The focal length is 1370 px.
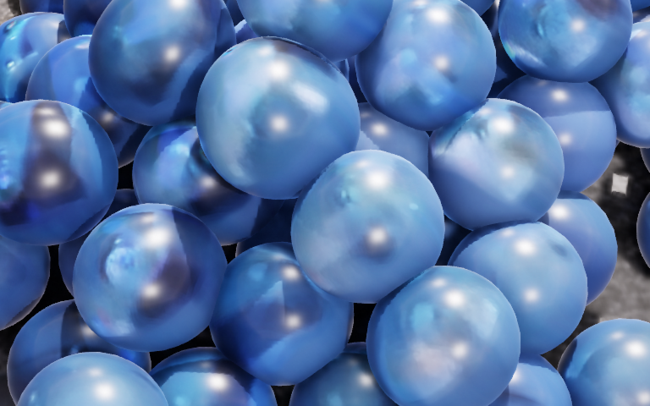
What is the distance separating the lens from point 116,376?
539mm

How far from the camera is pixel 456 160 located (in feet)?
1.962

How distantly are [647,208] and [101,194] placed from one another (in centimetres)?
26.3

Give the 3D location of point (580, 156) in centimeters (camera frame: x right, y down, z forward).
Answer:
(11.9, -2.2, 63.9)

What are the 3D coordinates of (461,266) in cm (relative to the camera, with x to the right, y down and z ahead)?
(6.0, 2.8, 59.6)

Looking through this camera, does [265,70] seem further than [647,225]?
No

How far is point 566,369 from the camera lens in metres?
0.604

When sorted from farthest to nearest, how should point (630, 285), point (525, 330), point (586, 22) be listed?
point (630, 285)
point (586, 22)
point (525, 330)

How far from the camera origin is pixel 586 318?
2.197 ft

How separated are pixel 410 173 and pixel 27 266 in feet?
0.604

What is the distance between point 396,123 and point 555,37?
3.39 inches

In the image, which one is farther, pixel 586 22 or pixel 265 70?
pixel 586 22

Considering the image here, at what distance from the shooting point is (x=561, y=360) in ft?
2.012

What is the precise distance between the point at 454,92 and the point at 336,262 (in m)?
0.099

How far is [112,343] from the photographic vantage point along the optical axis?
1.897ft

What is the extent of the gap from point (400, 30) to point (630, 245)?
0.188 meters

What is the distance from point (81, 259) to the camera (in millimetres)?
574

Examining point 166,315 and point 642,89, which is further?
point 642,89

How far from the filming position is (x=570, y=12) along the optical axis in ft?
2.055

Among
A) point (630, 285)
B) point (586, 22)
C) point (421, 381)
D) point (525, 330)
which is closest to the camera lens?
point (421, 381)

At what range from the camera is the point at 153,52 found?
591 millimetres

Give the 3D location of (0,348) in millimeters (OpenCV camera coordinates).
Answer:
(-153, 68, 644)
